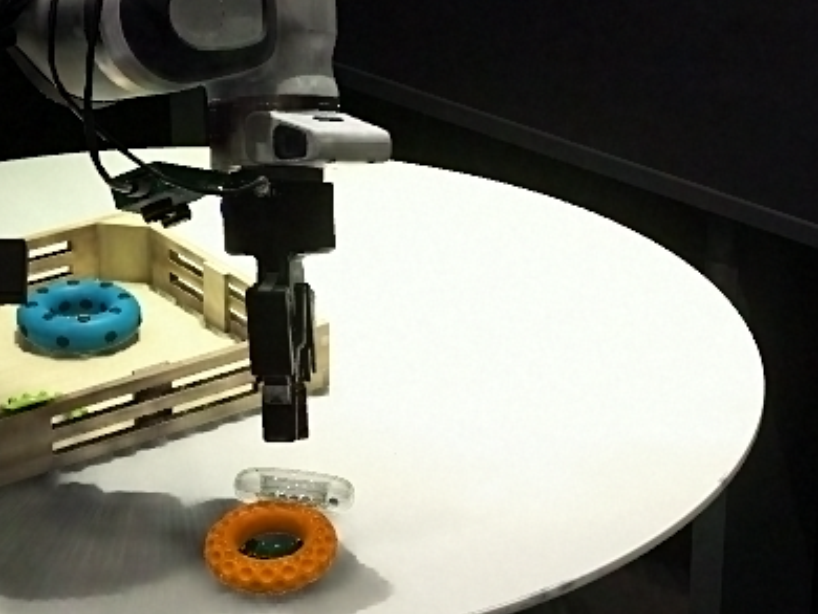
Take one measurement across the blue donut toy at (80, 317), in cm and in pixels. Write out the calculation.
Physical span ~ 9.6 cm
Opposite edges: (16, 317), (142, 317)
Span in the image = 142 - 16 = 126 px
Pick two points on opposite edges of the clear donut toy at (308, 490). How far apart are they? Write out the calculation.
Physical span ~ 8.1 cm
Opposite edges: (235, 481), (354, 497)
Span in the image = sqrt((354 - 235)**2 + (497 - 481)**2) = 120 px
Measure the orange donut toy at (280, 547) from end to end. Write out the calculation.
Physical span ~ 8.8 cm
Opposite edges: (205, 547), (337, 547)
Span in the image = 337 - 205 = 132 px
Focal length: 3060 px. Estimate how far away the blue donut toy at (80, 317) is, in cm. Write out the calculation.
Distance = focal length * physical span / span in the image = 3060 * 9.6 / 126 = 233.1 cm
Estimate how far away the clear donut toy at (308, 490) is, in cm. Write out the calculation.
Distance = focal length * physical span / span in the image = 3060 * 8.1 / 120 = 206.6 cm
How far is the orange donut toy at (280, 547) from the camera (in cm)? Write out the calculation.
Distance = focal length * physical span / span in the image = 3060 * 8.8 / 132 = 204.0 cm
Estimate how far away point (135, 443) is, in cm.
221.0
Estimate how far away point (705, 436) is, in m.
2.231
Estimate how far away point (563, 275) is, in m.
2.504
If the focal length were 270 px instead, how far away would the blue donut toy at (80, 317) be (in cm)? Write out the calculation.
Distance = focal length * physical span / span in the image = 270 * 9.6 / 126 = 20.6 cm
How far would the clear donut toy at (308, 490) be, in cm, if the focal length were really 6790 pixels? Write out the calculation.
Distance = focal length * physical span / span in the image = 6790 * 8.1 / 120 = 458.3 cm
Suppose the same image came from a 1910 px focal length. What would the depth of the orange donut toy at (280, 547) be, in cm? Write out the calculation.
Distance = focal length * physical span / span in the image = 1910 * 8.8 / 132 = 127.3 cm
